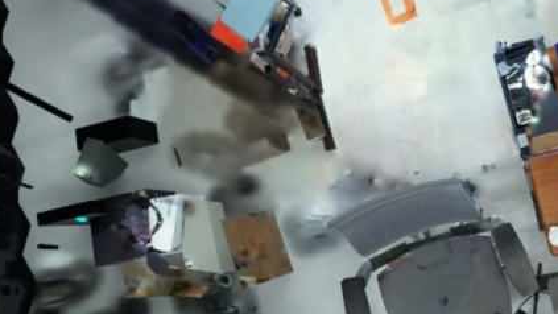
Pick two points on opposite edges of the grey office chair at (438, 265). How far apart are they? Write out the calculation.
True span ≈ 65.7 cm
Edges: (343, 295), (520, 240)
Span in pixels = √((520 - 343)² + (295 - 240)²) = 185 px
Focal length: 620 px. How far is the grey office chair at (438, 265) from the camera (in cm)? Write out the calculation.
Depth = focal length × true span / span in pixels = 620 × 65.7 / 185 = 220.2 cm
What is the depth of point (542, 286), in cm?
276.6
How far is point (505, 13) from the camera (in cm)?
303.0
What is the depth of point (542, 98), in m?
2.273
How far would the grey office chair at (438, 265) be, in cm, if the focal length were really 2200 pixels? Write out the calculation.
Depth = focal length × true span / span in pixels = 2200 × 65.7 / 185 = 781.3 cm
